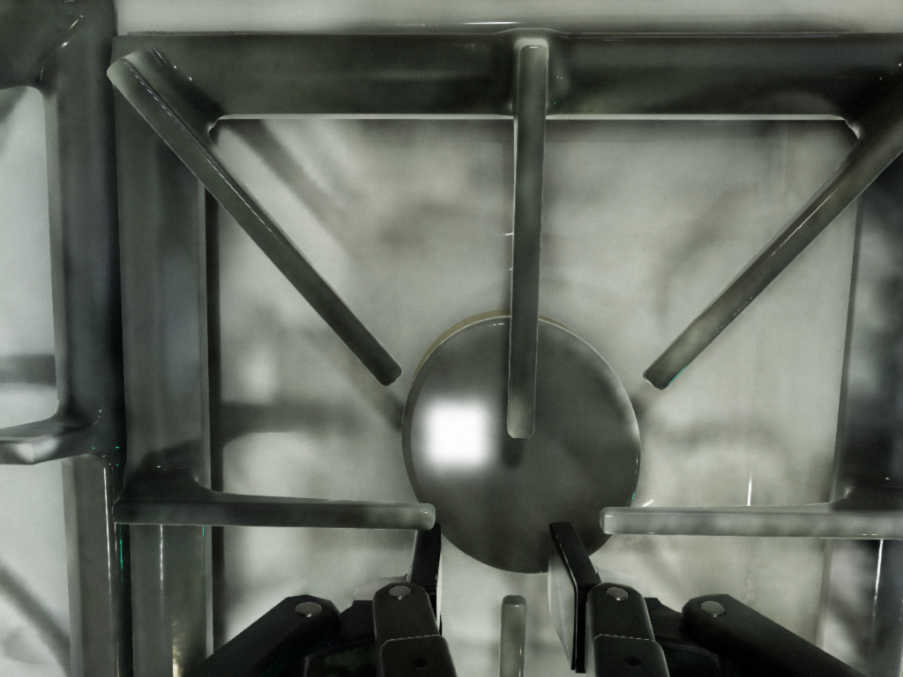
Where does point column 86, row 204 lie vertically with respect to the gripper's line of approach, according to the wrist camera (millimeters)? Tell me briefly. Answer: Move 99mm up.
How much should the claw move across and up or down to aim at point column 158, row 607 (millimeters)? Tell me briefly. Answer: Adjust 100mm to the left and 21mm down.
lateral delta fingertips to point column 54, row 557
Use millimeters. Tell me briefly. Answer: My estimate is 147mm to the left.
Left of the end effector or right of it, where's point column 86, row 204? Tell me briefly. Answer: Point column 86, row 204? left.
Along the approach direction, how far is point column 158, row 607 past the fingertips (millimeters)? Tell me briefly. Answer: Point column 158, row 607: 10mm.
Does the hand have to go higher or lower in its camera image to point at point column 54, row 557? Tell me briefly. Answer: Down, in the image.
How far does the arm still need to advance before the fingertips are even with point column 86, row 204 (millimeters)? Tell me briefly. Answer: About 12mm along the axis.
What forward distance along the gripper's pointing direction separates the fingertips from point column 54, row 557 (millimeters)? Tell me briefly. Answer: Estimated 36mm.
